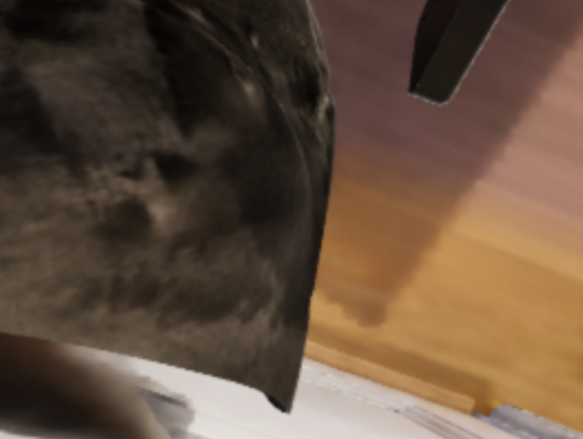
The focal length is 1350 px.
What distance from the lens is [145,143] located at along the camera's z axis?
234 mm

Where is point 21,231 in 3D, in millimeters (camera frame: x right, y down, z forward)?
(-43, 2, 224)

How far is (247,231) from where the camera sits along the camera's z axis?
25.8cm

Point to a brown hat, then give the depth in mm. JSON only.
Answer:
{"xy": [165, 167], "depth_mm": 237}

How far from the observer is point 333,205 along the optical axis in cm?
139.1

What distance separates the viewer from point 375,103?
1398 millimetres

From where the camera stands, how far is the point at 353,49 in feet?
4.577

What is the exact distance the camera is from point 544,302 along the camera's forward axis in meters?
1.424

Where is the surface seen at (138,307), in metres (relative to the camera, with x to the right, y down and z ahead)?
(-0.026, 0.015, 0.241)

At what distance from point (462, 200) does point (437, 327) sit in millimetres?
135

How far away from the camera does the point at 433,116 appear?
1407mm

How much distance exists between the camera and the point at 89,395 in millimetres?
368
